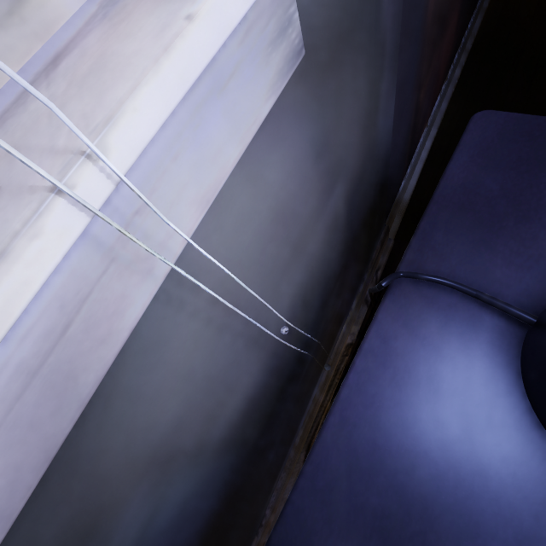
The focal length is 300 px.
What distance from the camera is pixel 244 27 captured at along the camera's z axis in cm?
15.1

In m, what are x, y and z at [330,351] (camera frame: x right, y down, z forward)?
(0.146, 0.200, 0.769)

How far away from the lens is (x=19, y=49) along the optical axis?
127 mm

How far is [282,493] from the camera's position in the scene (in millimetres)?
727

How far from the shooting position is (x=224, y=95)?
6.05 inches

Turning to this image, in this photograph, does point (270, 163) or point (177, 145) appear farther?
point (270, 163)

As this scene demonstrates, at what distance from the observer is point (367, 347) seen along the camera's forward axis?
22.0 cm

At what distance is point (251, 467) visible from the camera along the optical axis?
0.479 meters

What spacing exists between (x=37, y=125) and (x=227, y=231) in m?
0.134

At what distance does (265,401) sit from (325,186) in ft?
1.008

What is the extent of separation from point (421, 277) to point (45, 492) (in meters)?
0.263

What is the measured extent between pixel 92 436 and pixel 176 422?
82 millimetres

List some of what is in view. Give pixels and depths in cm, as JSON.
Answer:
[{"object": "blind pull cord", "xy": [90, 146], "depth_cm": 8.4}]

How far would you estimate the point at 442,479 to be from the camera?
7.03 inches

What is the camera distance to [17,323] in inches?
4.10

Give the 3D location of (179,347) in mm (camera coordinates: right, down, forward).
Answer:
(-68, 54, 222)

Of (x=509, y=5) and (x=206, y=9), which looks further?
(x=509, y=5)
